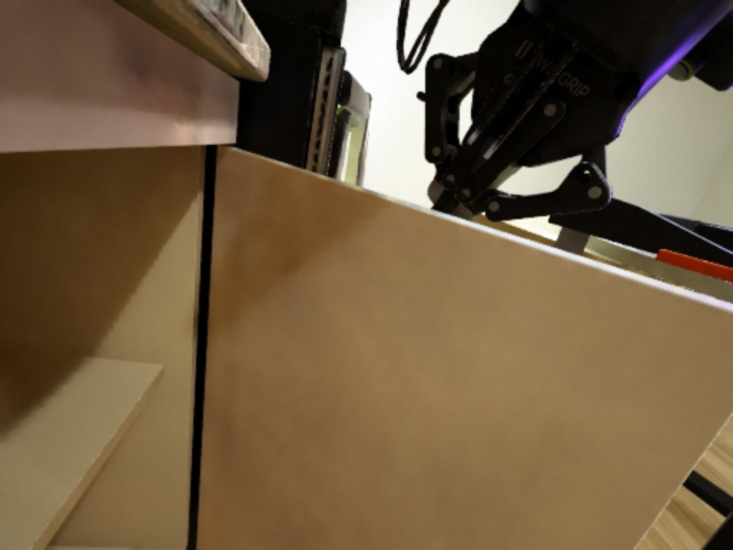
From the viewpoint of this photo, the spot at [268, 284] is 31.6 centimeters away.
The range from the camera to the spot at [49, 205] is 33.7 centimeters.
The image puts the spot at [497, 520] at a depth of 19.9 centimeters.
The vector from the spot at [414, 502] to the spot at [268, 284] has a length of 20.8 centimeters.
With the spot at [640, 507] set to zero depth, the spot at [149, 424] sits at 28.9 centimeters.
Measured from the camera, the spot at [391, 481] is 25.0 centimeters away.
